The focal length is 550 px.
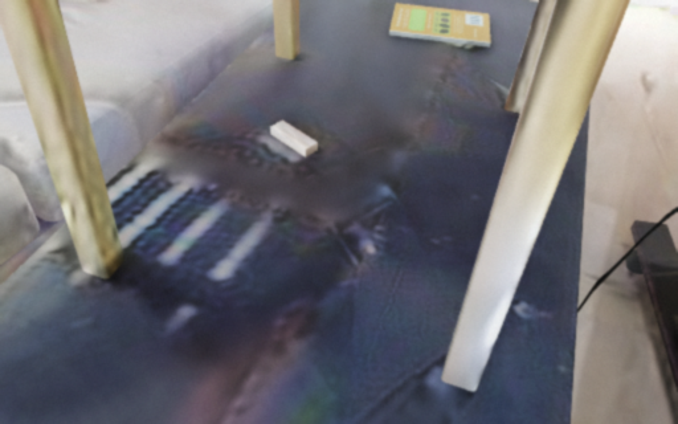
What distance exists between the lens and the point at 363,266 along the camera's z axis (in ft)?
2.14

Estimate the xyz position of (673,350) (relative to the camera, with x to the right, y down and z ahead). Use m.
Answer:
(0.578, 0.239, 0.955)

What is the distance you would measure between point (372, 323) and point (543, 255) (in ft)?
0.79

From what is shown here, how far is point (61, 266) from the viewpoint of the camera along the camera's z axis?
632 millimetres

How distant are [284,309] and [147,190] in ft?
0.88

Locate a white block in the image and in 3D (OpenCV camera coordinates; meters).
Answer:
[293, 135], at (-0.067, -0.111, 0.806)

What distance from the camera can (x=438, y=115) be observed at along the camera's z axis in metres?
0.89

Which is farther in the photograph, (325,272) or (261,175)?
(261,175)

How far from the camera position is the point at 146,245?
661mm

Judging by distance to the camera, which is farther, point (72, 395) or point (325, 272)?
point (325, 272)

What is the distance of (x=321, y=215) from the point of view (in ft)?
2.34

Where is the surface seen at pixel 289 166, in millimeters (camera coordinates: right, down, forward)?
(-70, -64, 780)

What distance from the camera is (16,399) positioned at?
51.7cm

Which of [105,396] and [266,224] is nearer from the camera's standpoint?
[105,396]

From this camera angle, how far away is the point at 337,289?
627 mm

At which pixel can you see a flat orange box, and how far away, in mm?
[424, 29], 1084 mm

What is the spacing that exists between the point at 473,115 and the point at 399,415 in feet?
1.74

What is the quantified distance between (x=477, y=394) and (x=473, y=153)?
390mm

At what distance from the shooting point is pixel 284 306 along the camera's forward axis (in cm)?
60.7
